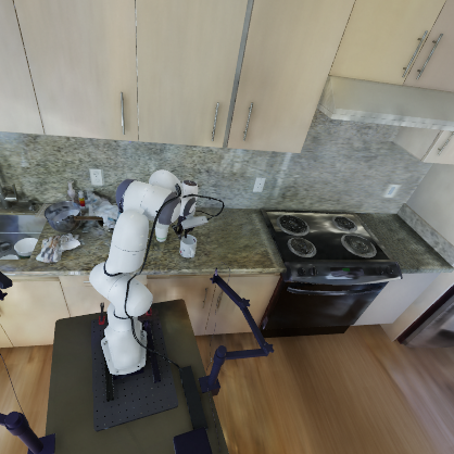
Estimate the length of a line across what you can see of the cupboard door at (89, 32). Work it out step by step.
Actual size ~ 41.3 cm
Opposite edges: (21, 34), (135, 31)
Size in pixels = sqrt((135 - 21)**2 + (34 - 31)**2) = 114 px
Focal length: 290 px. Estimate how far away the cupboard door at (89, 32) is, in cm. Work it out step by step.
Distance = focal length * actual size / size in pixels = 290 * 41.3 / 114 = 105.1 cm
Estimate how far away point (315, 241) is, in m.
1.936
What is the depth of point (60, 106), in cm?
124.0
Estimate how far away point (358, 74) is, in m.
1.336
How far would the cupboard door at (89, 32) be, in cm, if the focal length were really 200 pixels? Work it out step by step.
Distance = focal length * actual size / size in pixels = 200 * 41.3 / 114 = 72.5 cm
